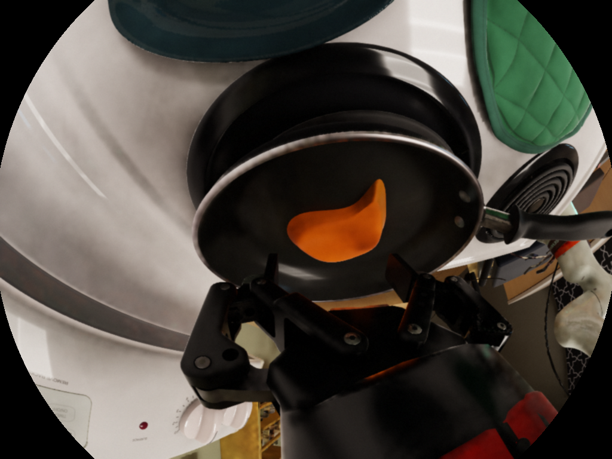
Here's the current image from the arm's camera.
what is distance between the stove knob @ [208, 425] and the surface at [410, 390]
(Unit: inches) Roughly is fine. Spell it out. eight inches
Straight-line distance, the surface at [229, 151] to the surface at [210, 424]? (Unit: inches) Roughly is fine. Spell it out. nine inches
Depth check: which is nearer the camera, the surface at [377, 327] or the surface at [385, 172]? the surface at [377, 327]
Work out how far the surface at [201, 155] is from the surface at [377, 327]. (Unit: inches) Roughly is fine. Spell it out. five inches
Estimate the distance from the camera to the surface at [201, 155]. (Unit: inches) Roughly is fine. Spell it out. five inches
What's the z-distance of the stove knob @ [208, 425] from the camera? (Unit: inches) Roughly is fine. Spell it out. five inches
